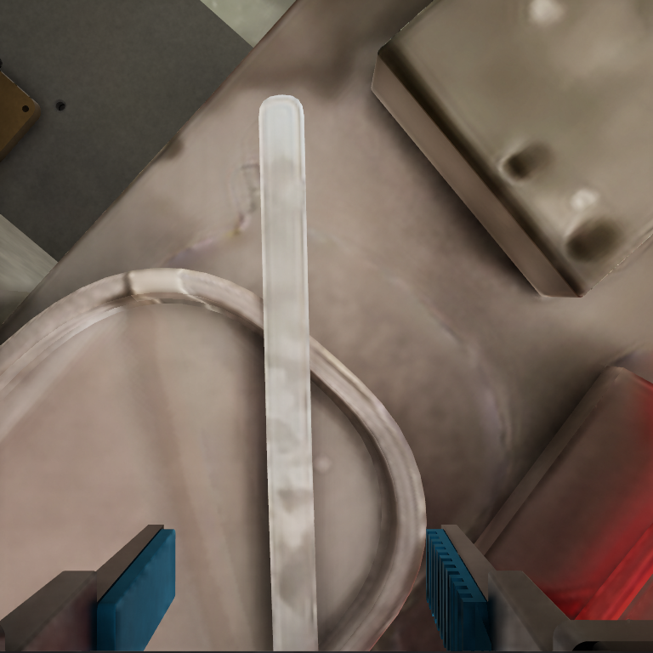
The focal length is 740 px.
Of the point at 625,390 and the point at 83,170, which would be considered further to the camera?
the point at 83,170

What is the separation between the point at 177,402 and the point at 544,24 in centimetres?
16.1

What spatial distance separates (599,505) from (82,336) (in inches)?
6.71

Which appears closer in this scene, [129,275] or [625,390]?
[129,275]

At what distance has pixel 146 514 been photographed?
22.2cm

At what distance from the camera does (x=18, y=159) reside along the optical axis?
0.732m

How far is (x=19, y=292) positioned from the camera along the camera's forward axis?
26.8 cm

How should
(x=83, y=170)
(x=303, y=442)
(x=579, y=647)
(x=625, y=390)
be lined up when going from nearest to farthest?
(x=579, y=647), (x=303, y=442), (x=625, y=390), (x=83, y=170)

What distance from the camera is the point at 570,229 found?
22.8cm

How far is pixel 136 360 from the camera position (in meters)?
0.222

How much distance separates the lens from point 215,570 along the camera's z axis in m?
0.222

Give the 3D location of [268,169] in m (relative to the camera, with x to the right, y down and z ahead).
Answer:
(-0.016, -0.044, 0.208)

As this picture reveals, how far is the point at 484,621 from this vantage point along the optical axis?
4.74 inches

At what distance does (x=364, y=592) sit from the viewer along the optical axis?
220 mm

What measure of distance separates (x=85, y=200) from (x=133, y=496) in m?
0.568

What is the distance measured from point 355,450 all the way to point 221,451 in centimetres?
4.0

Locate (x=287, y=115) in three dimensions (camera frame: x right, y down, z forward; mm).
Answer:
(-11, -59, 207)

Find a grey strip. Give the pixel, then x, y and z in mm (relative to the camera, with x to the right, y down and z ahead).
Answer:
(289,250), at (-10, -21, 208)
